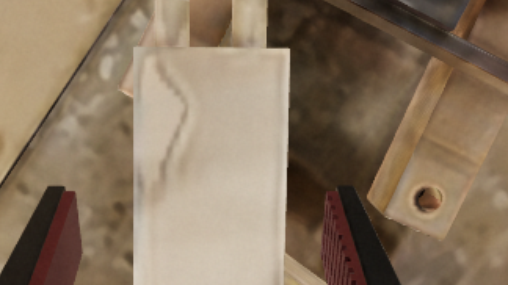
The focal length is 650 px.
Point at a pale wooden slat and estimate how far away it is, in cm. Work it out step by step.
Location: (206, 132)
Edge pixels: (133, 212), (284, 212)
Span in pixels = 284 - 133 = 151 px
Actual span ≈ 4.3 cm
Distance = focal length * actual span / span in pixels = 650 * 4.3 / 151 = 18.5 cm
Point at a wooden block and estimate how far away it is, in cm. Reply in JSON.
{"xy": [422, 171], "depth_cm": 23.5}
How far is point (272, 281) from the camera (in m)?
0.184
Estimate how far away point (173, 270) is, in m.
0.183
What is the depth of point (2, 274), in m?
0.140
